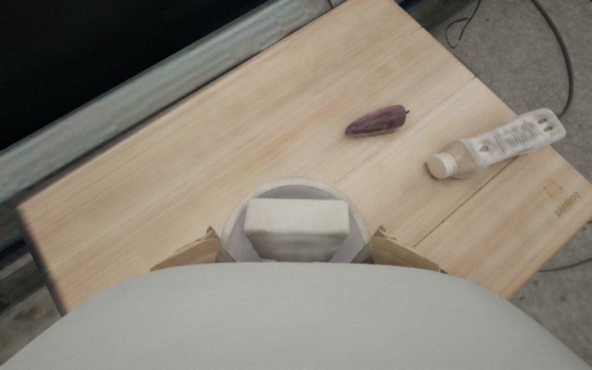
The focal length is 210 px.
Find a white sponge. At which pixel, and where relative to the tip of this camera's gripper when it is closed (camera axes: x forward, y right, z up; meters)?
[295,227], offset (-0.029, 0.000, 0.020)

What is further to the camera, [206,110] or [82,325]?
[206,110]

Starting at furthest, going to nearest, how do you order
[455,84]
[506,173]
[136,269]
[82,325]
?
[455,84], [506,173], [136,269], [82,325]

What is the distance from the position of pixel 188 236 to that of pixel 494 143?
497mm

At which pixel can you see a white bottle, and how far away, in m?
(478, 153), 0.321 m

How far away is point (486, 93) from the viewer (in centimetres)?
40.9

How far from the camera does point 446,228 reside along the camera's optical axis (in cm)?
35.2

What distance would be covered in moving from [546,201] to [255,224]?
0.501 meters

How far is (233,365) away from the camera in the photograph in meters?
0.019

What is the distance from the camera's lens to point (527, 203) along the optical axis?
0.361 meters

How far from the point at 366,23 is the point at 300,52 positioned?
0.156m

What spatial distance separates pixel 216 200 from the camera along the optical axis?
0.361m

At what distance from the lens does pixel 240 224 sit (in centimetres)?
16.6

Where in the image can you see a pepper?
(391, 120)

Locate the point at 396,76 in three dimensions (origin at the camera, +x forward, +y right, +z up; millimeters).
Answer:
(417, 195, 210)

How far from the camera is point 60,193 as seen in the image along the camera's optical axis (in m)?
0.363

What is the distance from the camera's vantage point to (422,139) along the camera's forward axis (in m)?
0.387

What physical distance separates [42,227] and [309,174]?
0.445m

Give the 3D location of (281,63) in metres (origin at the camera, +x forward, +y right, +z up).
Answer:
(0.423, -0.028, 0.239)

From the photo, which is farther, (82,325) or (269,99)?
(269,99)
